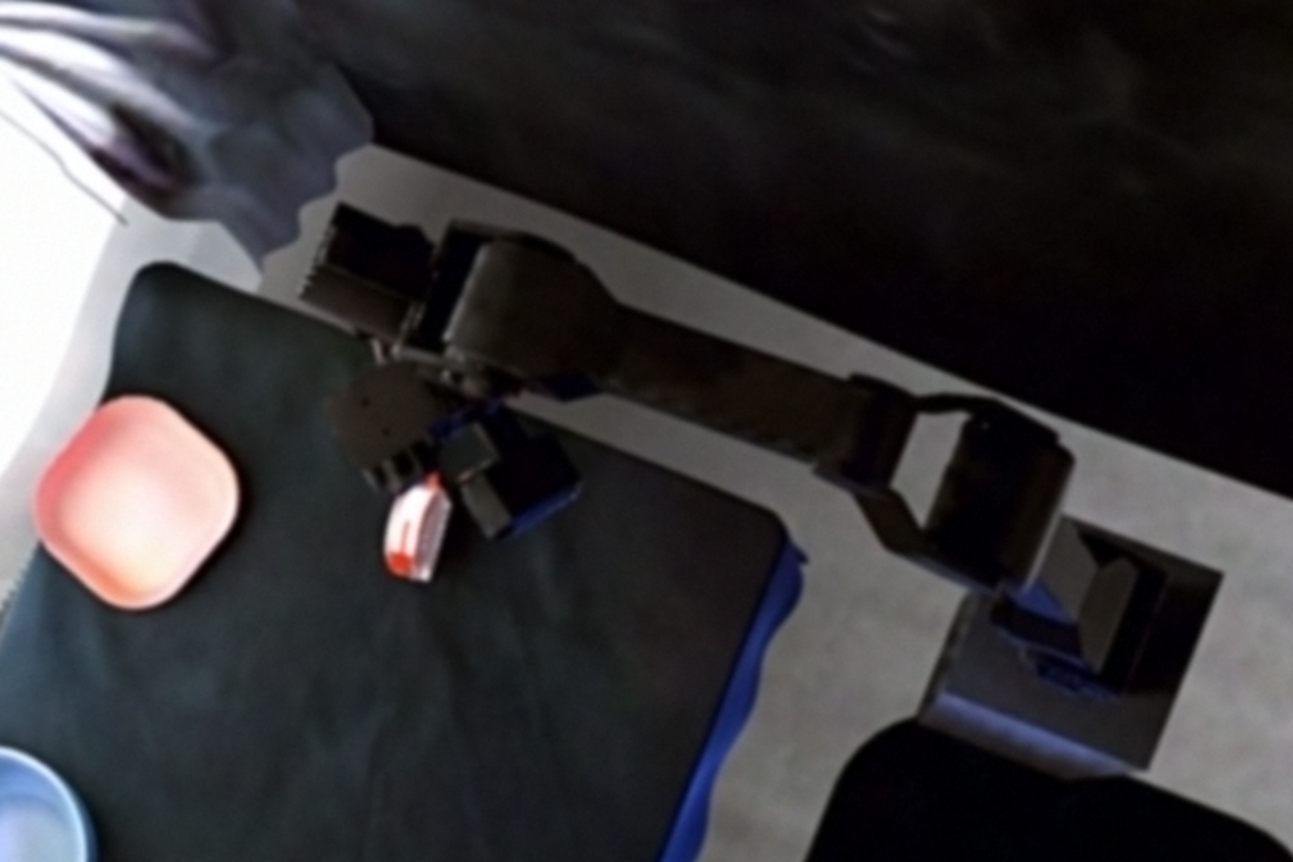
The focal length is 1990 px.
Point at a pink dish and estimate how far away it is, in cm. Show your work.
Position in the image: (171, 508)
Endpoints: (75, 573), (195, 430)
Span in the image = √((195 - 75)² + (573 - 430)²) = 187 px
Real span ≈ 13.3 cm
Depth = focal length · real span / span in the image = 1990 · 13.3 / 187 = 141.5 cm
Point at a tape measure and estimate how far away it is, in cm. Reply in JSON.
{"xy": [422, 531], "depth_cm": 133.9}
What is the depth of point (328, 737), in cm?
139.4
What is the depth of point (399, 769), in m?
1.38
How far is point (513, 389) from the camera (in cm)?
98.1
